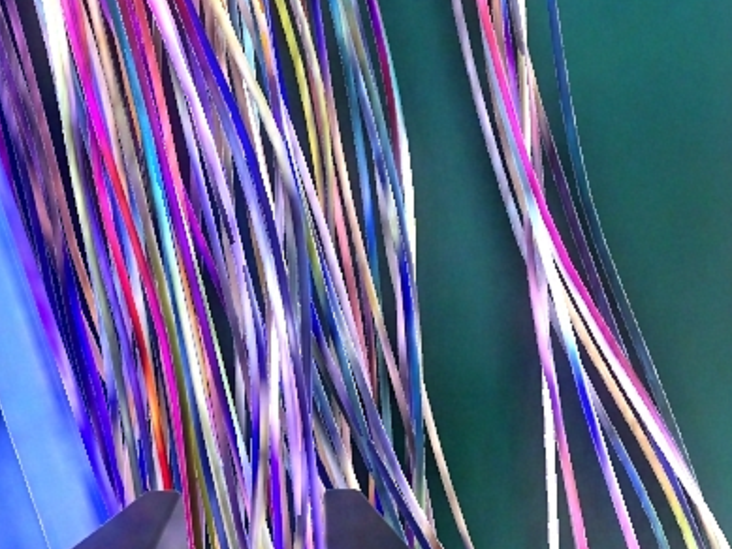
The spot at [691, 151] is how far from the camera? 128 mm
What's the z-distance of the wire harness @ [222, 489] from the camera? 105 mm
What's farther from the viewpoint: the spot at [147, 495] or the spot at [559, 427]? the spot at [559, 427]
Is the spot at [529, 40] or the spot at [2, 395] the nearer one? the spot at [2, 395]
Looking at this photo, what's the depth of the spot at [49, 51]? 108 mm
